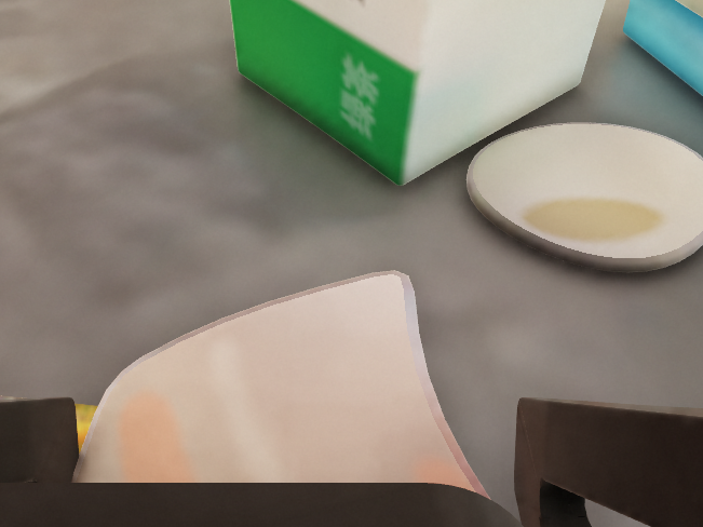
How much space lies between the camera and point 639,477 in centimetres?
7.2

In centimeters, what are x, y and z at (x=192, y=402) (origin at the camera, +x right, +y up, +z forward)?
(-2.4, -2.1, 12.4)

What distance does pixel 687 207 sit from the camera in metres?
0.205

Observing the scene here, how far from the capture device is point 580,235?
198 mm

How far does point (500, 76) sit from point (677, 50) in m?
0.071

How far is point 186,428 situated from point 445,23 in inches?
4.24

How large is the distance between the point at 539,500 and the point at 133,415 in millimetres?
60

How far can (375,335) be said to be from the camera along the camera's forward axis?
0.133m

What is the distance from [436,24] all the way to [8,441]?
0.125 meters

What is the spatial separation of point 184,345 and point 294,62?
116 millimetres

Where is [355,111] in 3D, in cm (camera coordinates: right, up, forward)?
(0.1, 4.0, 21.2)

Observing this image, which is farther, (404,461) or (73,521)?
(404,461)

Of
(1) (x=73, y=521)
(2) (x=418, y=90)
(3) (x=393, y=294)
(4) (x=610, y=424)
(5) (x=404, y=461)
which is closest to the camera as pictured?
(1) (x=73, y=521)

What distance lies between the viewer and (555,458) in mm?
96

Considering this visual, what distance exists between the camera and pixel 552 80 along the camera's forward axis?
0.234 metres

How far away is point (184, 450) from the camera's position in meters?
0.118

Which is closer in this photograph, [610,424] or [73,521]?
[73,521]

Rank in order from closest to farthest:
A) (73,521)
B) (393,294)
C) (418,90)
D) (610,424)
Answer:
(73,521) → (610,424) → (393,294) → (418,90)

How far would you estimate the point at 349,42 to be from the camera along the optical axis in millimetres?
199

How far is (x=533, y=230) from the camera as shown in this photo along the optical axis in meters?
0.199

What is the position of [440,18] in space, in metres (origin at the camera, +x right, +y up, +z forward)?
(0.019, 0.054, 0.176)
